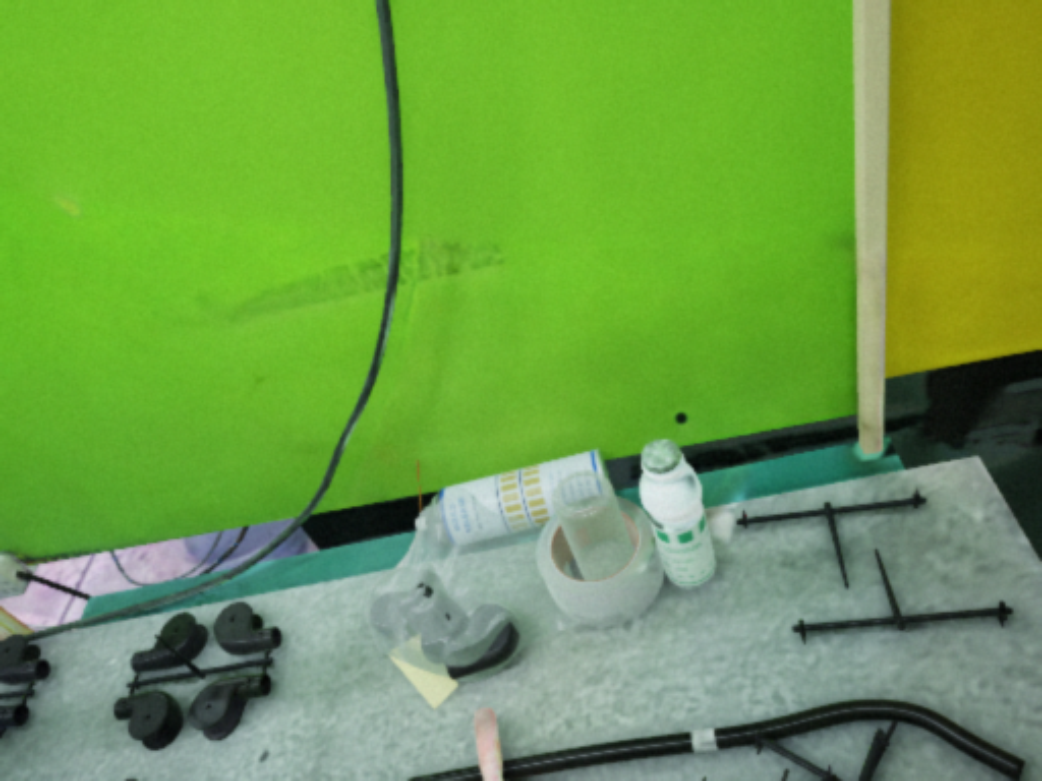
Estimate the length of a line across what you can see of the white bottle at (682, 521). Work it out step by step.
Real span ≈ 4.4 cm
Endpoints: (651, 528), (706, 517)
Span in the image = √((706 - 651)² + (528 - 517)²) = 56 px
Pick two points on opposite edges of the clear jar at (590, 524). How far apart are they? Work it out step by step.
Real span ≈ 4.9 cm
Endpoints: (565, 535), (620, 513)
Span in the image = √((620 - 565)² + (535 - 513)²) = 59 px
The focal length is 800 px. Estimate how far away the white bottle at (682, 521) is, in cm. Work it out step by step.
Distance from the camera = focal length · real span / span in the image = 800 · 4.4 / 56 = 62.9 cm
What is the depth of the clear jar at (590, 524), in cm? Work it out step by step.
Distance from the camera = focal length · real span / span in the image = 800 · 4.9 / 59 = 66.4 cm
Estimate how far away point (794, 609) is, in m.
0.66
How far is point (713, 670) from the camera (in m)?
0.64
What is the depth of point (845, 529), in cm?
69.4
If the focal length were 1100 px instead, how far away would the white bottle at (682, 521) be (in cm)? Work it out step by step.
Distance from the camera = focal length · real span / span in the image = 1100 · 4.4 / 56 = 86.4 cm
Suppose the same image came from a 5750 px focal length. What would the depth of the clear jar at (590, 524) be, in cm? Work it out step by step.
Distance from the camera = focal length · real span / span in the image = 5750 · 4.9 / 59 = 477.5 cm
